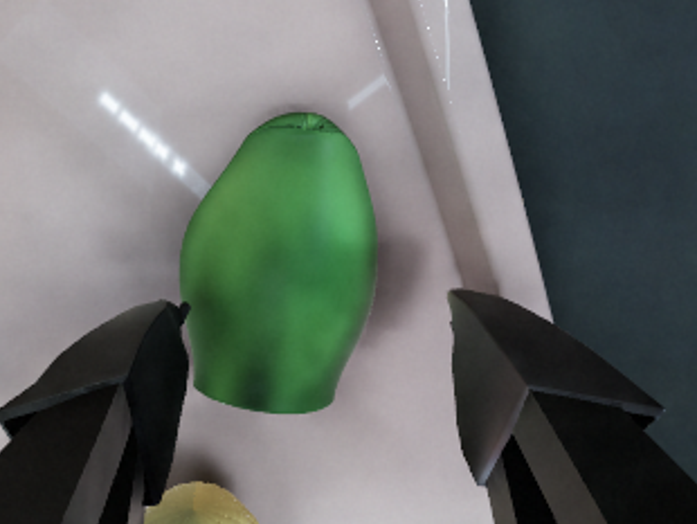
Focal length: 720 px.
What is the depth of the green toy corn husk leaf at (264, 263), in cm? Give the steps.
Actual size ≈ 3.4 cm
Endpoints: (180, 263), (377, 263)
Apparent size = 377 - 180 = 197 px
Distance from the camera = focal length * actual size / apparent size = 720 * 3.4 / 197 = 12.4 cm
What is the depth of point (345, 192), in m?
0.114
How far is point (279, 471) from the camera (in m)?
0.158
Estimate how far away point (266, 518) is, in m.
0.166
